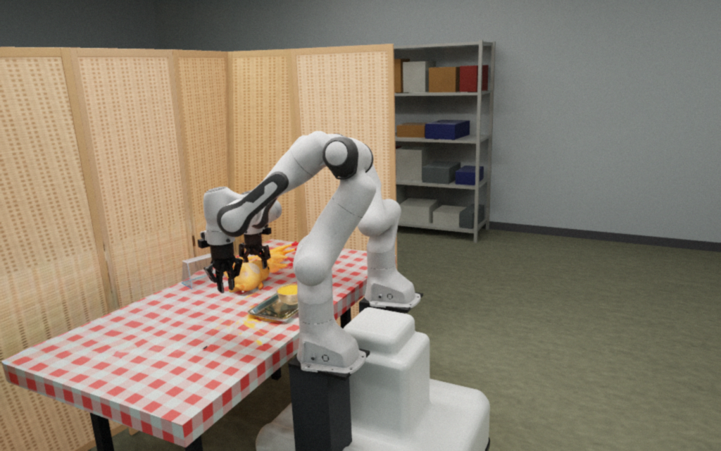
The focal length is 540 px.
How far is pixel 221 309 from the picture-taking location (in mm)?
2116

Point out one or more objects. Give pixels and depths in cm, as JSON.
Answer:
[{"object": "silver metal tray", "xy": [277, 305], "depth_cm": 213.1}]

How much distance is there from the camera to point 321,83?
9.643 feet

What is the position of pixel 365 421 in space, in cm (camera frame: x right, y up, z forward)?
(1.6, -69.2, 190.7)

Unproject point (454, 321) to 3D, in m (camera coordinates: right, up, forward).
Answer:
(0.613, -0.627, 3.529)

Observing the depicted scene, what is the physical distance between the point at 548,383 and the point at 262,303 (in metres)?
1.615

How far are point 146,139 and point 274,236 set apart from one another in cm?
99.5

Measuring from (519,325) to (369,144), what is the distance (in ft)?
5.031

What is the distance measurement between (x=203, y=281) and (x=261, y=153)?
0.950 meters

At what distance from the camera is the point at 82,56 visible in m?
2.112

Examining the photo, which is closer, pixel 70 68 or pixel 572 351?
pixel 70 68

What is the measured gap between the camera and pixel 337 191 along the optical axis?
157.7 centimetres

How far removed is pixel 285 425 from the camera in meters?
1.974

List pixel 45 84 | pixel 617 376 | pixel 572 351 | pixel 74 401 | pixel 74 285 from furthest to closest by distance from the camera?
pixel 572 351 → pixel 617 376 → pixel 74 285 → pixel 45 84 → pixel 74 401

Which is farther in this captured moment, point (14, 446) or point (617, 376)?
point (617, 376)

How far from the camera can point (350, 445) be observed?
1.861 meters

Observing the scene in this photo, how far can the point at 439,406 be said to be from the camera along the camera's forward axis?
2.051m

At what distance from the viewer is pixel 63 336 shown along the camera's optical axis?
6.372 ft
